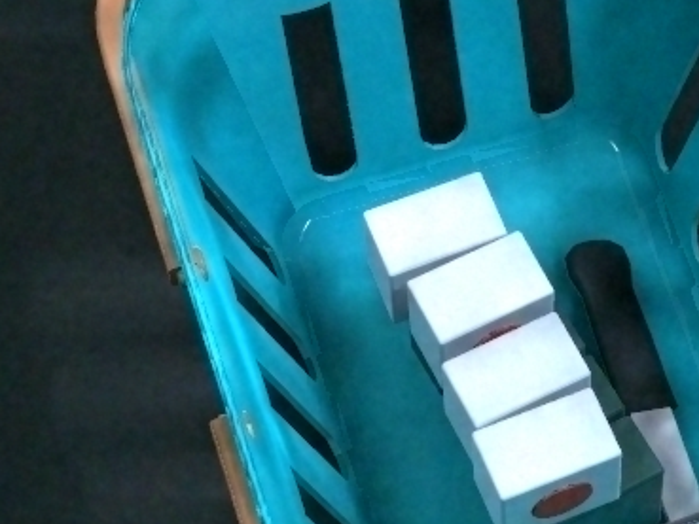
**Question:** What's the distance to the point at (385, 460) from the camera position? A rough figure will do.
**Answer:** 96 centimetres, roughly.

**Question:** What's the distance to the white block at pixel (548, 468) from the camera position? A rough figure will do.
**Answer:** 88 centimetres, roughly.

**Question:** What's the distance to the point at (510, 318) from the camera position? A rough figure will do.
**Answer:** 91 centimetres, roughly.

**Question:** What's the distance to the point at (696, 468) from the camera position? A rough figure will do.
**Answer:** 96 centimetres, roughly.

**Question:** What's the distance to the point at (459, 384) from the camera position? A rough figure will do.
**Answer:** 89 centimetres, roughly.

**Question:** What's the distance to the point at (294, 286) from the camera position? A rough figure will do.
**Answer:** 98 centimetres, roughly.

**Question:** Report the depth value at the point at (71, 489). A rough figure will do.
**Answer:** Maybe 97 centimetres.

